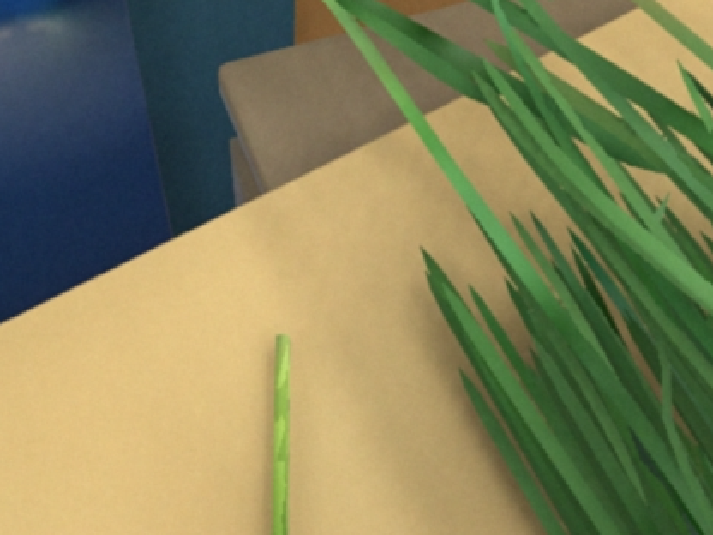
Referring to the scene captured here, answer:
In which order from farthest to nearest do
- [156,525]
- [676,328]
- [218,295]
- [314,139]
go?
1. [314,139]
2. [218,295]
3. [156,525]
4. [676,328]

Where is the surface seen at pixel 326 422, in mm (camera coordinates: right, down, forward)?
(-7, 36, 198)

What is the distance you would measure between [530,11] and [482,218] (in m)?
0.051

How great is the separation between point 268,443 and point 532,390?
0.197 ft

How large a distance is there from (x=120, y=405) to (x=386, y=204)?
88 millimetres

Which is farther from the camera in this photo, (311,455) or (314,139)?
(314,139)

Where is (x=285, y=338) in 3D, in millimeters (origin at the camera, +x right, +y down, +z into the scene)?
(-17, 17, 205)

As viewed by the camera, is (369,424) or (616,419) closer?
(616,419)

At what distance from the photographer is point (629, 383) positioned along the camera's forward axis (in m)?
0.167

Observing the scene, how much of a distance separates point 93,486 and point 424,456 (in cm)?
7.4

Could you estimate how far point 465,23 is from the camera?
31.3cm

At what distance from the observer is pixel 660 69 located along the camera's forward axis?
268mm

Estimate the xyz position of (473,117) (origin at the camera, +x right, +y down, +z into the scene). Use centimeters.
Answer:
(3.4, -4.4, 25.2)

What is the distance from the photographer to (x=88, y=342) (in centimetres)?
20.5

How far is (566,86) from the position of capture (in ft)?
0.612

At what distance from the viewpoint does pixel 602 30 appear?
10.85 inches

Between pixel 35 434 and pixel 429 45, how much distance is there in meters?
0.128

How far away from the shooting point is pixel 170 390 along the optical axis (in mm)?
200

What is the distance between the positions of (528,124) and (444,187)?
58 millimetres

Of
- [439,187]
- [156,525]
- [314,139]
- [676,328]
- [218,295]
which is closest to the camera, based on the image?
[676,328]

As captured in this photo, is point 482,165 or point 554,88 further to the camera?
point 482,165

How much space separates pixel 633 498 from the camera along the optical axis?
166 mm

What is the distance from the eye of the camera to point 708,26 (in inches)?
10.99
